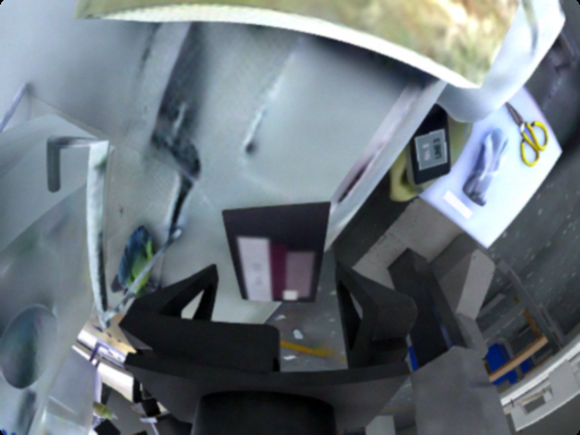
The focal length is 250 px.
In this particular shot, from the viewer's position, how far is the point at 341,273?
0.151m

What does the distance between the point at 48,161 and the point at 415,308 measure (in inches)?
7.09

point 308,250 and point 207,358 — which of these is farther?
point 308,250

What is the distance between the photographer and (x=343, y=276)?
0.477 feet

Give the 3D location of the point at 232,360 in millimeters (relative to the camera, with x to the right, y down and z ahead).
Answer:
(-20, 50, 75)

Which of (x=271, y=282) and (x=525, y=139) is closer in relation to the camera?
(x=271, y=282)

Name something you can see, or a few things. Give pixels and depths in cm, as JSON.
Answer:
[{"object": "yellow scissors", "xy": [517, 120], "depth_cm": 31.8}, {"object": "dark card", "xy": [282, 253], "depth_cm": 17.6}, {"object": "flat white strip", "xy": [459, 203], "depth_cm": 43.1}]

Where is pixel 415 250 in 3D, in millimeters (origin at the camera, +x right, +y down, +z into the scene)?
(468, 125, 842)

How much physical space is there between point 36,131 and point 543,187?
180.3cm

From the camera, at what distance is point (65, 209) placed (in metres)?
0.088

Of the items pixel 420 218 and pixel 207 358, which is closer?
pixel 207 358

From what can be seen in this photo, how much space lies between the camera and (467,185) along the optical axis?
1.310 feet

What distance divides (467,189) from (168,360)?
0.525 m

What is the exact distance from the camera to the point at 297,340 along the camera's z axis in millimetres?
1602

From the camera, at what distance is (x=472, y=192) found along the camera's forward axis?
0.393m

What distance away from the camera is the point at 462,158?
1.258ft

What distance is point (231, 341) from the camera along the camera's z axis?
0.083 meters
